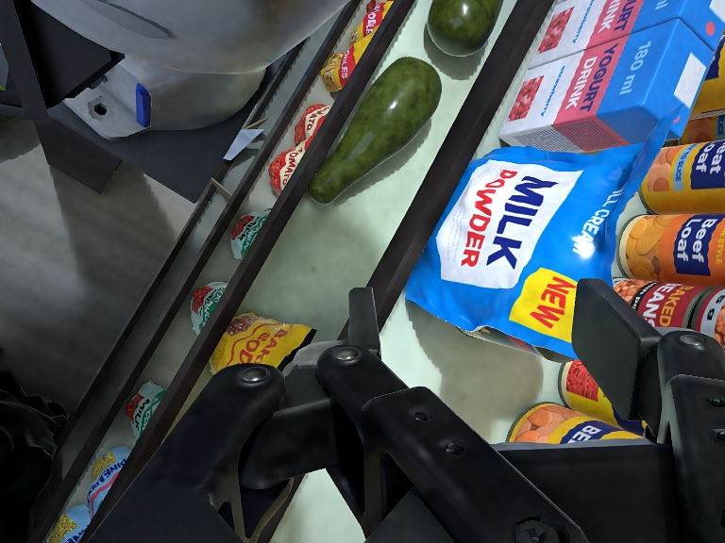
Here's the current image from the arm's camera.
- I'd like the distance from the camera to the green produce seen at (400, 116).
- roughly 63.1cm
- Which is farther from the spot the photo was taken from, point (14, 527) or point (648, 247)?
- point (14, 527)
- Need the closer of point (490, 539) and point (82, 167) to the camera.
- point (490, 539)
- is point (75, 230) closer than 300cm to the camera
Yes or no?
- yes
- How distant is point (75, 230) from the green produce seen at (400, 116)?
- roughly 89.8cm
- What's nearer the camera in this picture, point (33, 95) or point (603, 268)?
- point (33, 95)
